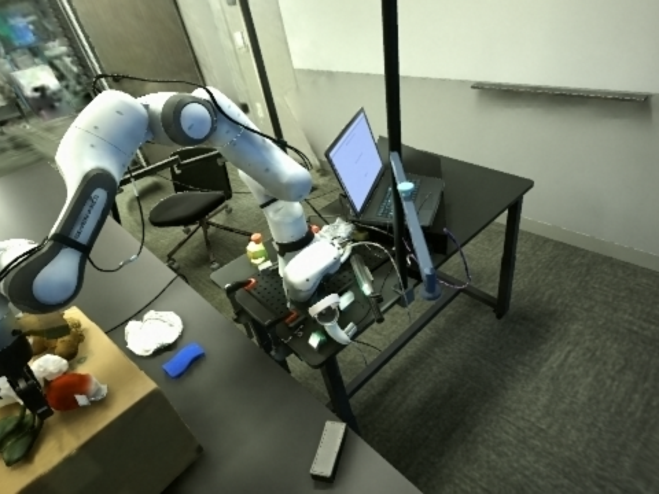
the blue sponge at pixel <184, 361> observed depth = 1.24 m
the vr headset at pixel <320, 266> distance to camera = 1.08 m
pixel <150, 328>-the vr controller at pixel <330, 312> closer to camera = The vr controller at pixel <330, 312>
